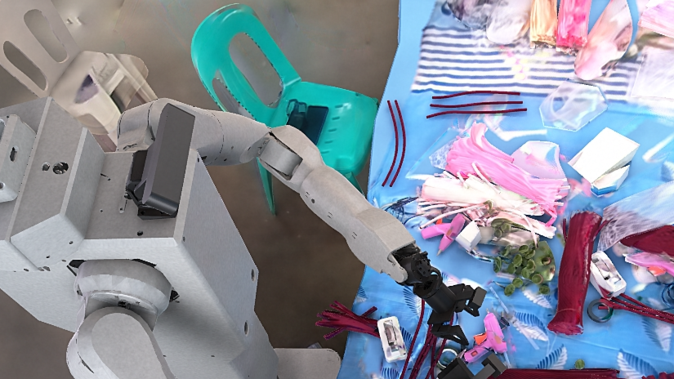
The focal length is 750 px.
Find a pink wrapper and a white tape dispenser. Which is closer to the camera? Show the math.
Pink wrapper: at (613, 26), depth ~ 214.5 cm
White tape dispenser: at (395, 339), depth ~ 183.1 cm
Depths: 183.1 < 214.5
Answer: white tape dispenser
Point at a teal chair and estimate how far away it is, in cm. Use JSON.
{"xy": [354, 135], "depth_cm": 255.7}
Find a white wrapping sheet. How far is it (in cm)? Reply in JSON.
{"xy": [660, 82], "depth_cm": 205.2}
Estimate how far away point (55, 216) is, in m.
1.106
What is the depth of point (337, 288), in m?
2.748
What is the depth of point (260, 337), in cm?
182.1
